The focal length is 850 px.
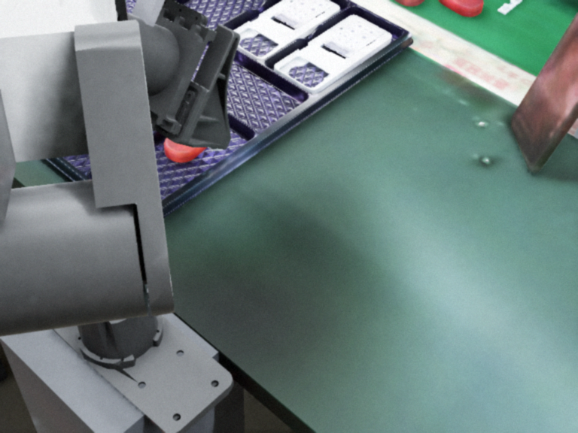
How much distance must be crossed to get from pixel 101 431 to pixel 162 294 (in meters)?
0.326

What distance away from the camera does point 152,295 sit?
350mm

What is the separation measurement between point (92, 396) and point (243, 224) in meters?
0.209

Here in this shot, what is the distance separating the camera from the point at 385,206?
0.795 m

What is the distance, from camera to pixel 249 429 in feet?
4.906

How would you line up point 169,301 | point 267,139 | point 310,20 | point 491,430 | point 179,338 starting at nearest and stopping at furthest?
point 169,301, point 491,430, point 179,338, point 267,139, point 310,20

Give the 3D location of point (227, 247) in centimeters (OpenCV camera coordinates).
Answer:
(-5.5, 2.8, 75.7)

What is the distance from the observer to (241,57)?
0.918 m

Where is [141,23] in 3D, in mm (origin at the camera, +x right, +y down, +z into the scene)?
(-111, -146, 644)

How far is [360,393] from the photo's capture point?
2.171 feet

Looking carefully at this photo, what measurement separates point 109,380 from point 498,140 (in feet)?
1.486

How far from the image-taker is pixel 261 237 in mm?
765

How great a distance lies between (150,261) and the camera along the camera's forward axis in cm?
34.2

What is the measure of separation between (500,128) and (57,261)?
2.055 feet

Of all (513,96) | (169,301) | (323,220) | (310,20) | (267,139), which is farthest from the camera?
(310,20)

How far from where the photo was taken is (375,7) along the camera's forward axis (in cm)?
100.8

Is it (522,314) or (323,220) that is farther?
(323,220)

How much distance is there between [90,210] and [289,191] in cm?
46.8

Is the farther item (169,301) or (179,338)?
(179,338)

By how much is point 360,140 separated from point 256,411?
800mm

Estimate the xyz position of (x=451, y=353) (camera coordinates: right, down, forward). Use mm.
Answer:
(132, 111, 688)

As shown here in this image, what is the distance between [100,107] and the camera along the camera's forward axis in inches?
13.25

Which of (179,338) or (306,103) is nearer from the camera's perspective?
(179,338)
